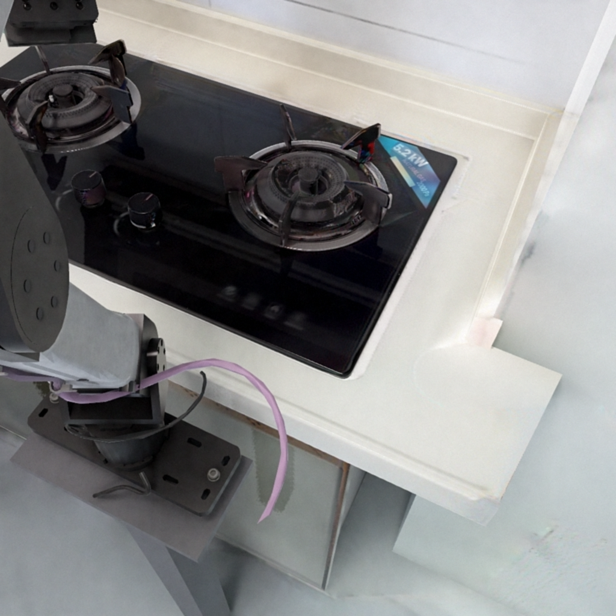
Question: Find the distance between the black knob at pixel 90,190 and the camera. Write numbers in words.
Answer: Seven hundred eighty-four millimetres

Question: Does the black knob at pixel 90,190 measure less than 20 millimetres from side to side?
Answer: No

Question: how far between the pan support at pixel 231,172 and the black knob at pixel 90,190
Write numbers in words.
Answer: One hundred seventy-nine millimetres

